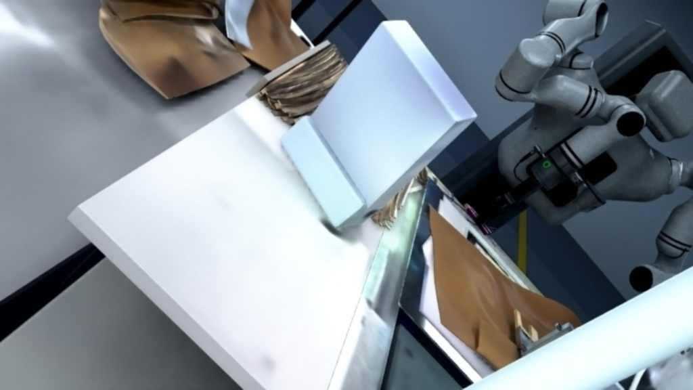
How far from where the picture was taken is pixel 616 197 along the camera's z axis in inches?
50.78

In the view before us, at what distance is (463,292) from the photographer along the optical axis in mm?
899

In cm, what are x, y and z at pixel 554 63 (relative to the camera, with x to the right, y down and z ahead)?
(38.2, -24.2, 110.5)

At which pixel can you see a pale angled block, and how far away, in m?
(367, 148), 0.753 m

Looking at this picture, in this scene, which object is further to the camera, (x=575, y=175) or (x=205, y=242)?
(x=575, y=175)

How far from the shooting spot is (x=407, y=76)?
0.69 m

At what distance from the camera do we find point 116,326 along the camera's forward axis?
59.4 centimetres

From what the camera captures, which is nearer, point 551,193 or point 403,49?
point 403,49

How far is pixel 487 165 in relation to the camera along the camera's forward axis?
148.6 centimetres

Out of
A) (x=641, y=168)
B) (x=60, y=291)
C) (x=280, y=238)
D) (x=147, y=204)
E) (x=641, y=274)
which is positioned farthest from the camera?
(x=60, y=291)

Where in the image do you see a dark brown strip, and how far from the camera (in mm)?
[284,91], 891 mm

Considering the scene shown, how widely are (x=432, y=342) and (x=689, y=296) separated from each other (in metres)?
0.65

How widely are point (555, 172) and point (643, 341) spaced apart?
1.06 m

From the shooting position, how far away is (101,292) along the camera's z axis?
1.989 ft

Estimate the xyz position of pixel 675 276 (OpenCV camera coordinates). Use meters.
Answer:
(0.074, 0.018, 0.135)

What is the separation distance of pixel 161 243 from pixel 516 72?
29.03 inches

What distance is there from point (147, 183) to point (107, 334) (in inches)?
6.00

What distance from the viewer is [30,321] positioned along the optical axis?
1.740ft

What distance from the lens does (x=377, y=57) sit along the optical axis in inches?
27.95
